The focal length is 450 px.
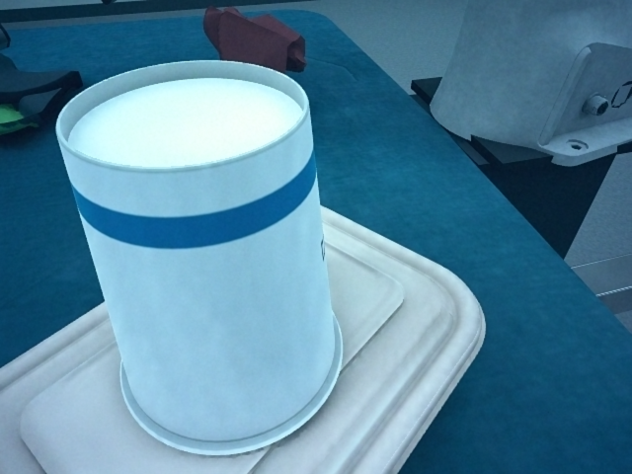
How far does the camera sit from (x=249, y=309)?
0.098 m

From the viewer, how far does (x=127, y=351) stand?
11.3cm

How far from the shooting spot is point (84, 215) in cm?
9.1

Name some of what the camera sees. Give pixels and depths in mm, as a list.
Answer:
- white paper cup (197,243): 85 mm
- beige container (436,407): 149 mm

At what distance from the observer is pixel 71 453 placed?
0.409 feet

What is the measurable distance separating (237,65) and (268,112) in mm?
21

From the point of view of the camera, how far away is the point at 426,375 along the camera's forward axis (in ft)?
0.500

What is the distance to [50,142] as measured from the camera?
15.31 inches

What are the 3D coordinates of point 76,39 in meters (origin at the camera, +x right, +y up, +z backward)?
(-0.314, 0.259, -0.594)

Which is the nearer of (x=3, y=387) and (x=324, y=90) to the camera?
(x=3, y=387)

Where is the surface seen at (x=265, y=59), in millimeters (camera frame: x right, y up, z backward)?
(-44, 153, -392)

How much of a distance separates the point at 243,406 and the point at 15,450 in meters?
0.069

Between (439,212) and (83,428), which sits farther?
(439,212)

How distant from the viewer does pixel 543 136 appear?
1.186 ft

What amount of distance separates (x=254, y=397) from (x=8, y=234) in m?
0.264

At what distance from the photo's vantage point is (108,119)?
0.323 feet

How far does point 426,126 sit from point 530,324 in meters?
0.225

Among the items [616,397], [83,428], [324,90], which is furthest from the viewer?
[324,90]
